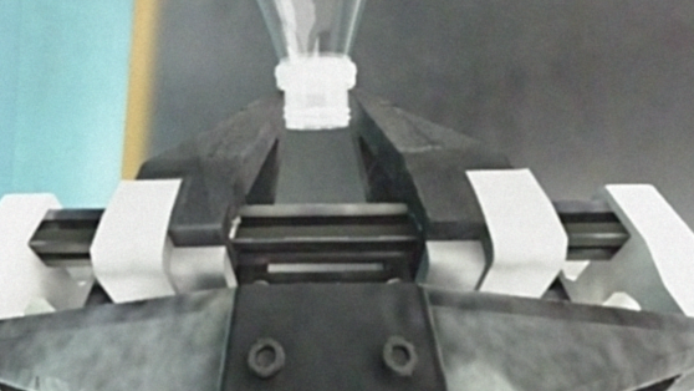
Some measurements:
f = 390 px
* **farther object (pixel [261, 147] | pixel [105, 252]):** pixel [261, 147]
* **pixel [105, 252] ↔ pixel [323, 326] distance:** 1.9 inches
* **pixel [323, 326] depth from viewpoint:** 2.1 inches
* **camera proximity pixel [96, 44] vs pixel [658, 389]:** pixel [658, 389]
